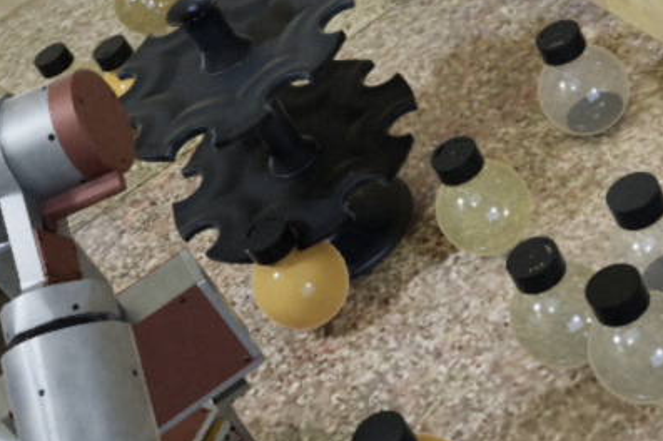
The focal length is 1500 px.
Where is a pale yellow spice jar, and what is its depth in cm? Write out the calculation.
Position in the image: (486, 211)
Endpoints: (444, 234), (527, 186)
Apparent size = √((527 - 444)² + (234 - 186)²) = 96 px
True size ≈ 8.0 cm
Distance from the camera = focal length · true size / apparent size = 1500 · 8.0 / 96 = 125.0 cm
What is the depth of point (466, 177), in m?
1.221
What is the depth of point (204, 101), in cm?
122.3
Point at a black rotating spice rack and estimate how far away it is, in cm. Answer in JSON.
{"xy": [221, 67], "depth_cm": 124.4}
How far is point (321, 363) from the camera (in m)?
1.260
